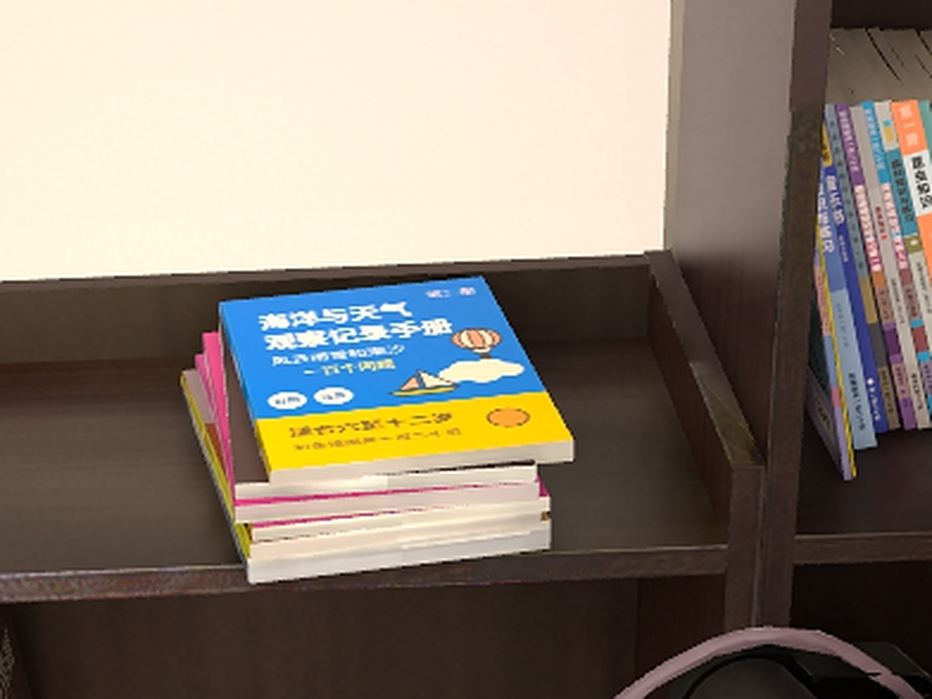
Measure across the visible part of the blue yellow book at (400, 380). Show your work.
Actual size ≈ 16.6 cm
Opposite edges: (245, 395), (532, 368)
Apparent size = sqrt((532 - 245)^2 + (395 - 368)^2) = 288 px
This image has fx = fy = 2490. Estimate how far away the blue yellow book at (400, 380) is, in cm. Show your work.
Depth = focal length * actual size / apparent size = 2490 * 16.6 / 288 = 143.5 cm
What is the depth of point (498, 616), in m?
1.710
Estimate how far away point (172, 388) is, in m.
1.583
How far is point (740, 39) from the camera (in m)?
1.377
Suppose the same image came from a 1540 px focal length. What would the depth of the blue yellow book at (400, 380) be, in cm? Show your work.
Depth = focal length * actual size / apparent size = 1540 * 16.6 / 288 = 88.8 cm
